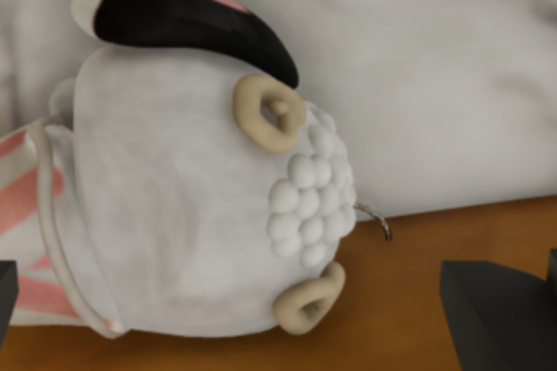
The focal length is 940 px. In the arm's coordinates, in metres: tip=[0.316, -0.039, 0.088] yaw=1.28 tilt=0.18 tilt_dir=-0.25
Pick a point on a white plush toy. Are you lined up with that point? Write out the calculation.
White plush toy: at (157, 199)
Going straight down, the gripper lands at: (231, 175)
Gap right in the image ≈ -0.018 m
Gap up in the image ≈ -0.007 m
Image right, in the arm's axes = (cos(yaw), sin(yaw)) = (cos(1.28), sin(1.28)) = (0.287, 0.958)
Image up, in the arm's axes = (-sin(yaw), cos(yaw)) = (-0.958, 0.287)
Move = gap right × image right + gap up × image up = -0.018 × (0.287, 0.958) + (-0.007) × (-0.958, 0.287) = (0.002, -0.019) m
Goal = tip + move = (0.316, -0.039) + (0.002, -0.019) = (0.318, -0.058) m
Distance to move = √(0.002² + (-0.019)²) = 0.019 m
Lined up (within 0.02 m)? 0.019 < 0.02, so yes
